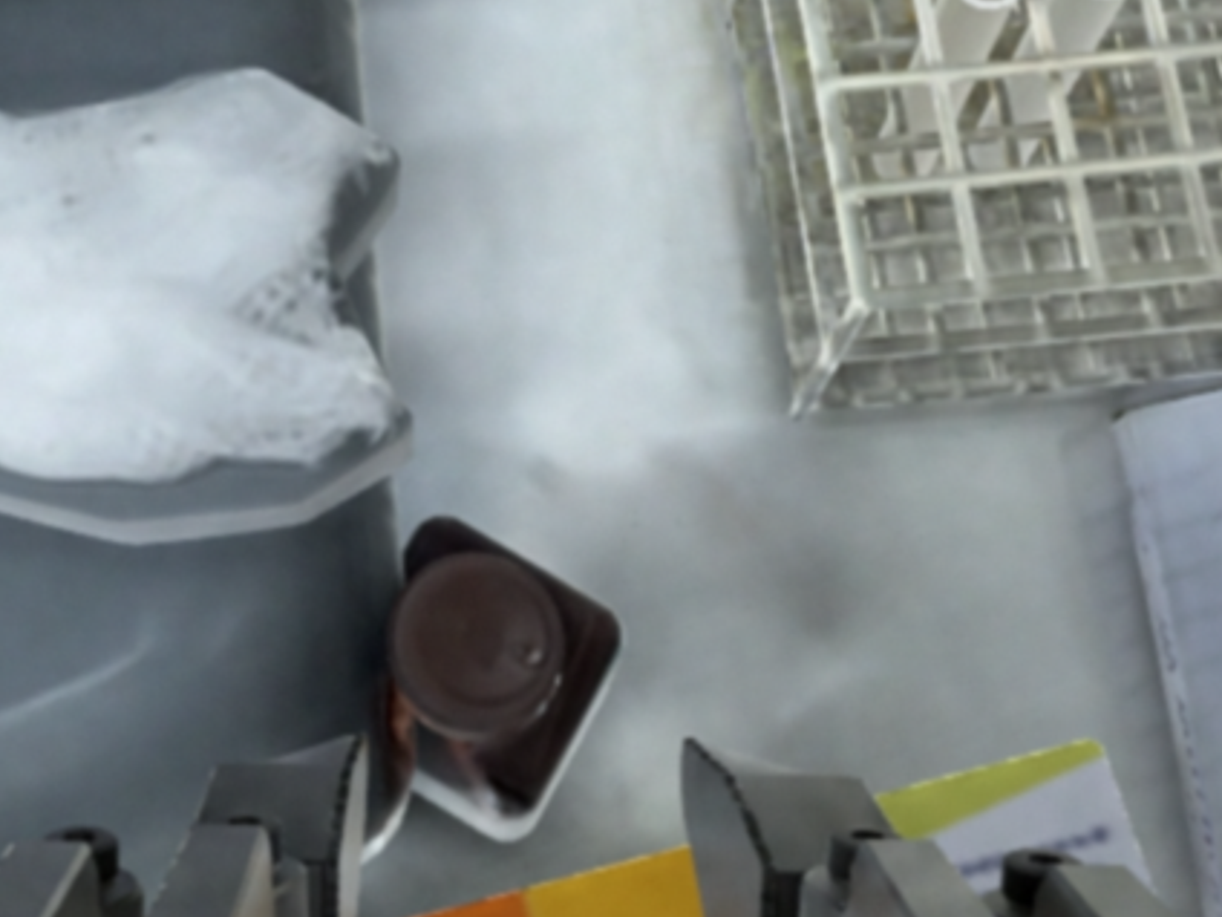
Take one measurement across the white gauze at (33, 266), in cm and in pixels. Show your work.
True size ≈ 6.0 cm
Edges: (30, 518), (36, 109)
Apparent size = √((36 - 30)² + (518 - 109)²) = 409 px
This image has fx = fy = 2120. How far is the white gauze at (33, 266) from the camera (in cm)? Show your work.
Distance = focal length × true size / apparent size = 2120 × 6.0 / 409 = 31.1 cm
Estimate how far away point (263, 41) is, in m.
0.329
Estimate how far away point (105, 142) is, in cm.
30.4
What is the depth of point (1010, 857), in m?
0.162
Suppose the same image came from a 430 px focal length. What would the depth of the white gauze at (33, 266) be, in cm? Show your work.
Distance = focal length × true size / apparent size = 430 × 6.0 / 409 = 6.3 cm
